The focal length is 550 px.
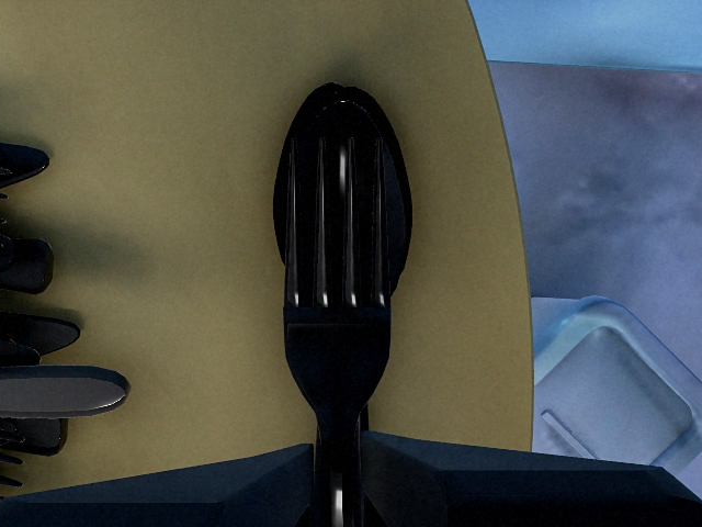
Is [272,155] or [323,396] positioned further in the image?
[272,155]

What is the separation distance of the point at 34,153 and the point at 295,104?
0.208 feet

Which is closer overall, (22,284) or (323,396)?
(323,396)

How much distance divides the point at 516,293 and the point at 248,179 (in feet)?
0.238

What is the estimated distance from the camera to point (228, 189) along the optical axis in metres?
0.135

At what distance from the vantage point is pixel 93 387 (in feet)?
0.385

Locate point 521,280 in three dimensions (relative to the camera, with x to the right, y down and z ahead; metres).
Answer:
(0.043, 0.004, 0.139)

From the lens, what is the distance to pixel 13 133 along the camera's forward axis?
133 mm

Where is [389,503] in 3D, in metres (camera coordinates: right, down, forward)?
(0.005, 0.028, 0.065)

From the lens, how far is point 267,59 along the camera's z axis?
0.436ft

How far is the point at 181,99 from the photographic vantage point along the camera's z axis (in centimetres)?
13.3

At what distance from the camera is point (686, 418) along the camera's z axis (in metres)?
0.646

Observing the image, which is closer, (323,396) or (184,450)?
(323,396)

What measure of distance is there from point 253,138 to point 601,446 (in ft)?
2.125

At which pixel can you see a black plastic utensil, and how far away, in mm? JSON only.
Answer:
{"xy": [30, 268], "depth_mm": 132}

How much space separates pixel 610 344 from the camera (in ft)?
2.086

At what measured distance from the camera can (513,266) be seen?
13.9 cm
